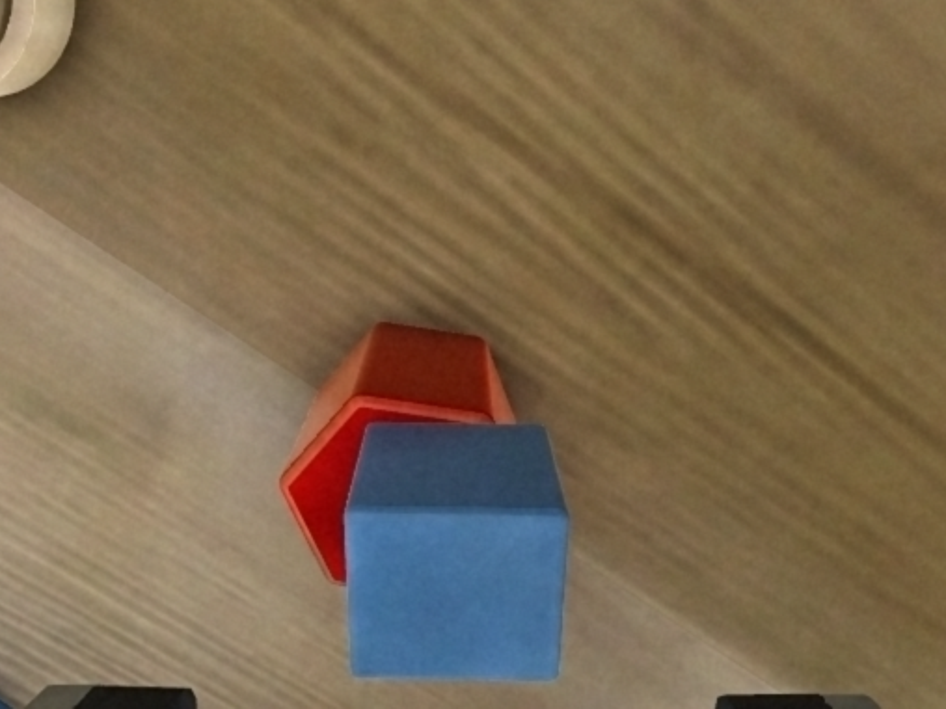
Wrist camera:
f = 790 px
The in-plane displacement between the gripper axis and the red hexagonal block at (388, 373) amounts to 0.5 inches left and 1.3 inches up.
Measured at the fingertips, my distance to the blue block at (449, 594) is 0.8 inches.
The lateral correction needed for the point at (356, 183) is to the left.
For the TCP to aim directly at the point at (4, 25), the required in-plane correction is 3.1 inches left and 3.7 inches up.
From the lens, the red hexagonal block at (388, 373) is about 5.4 inches away.
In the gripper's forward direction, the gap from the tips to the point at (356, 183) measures 2.9 inches.
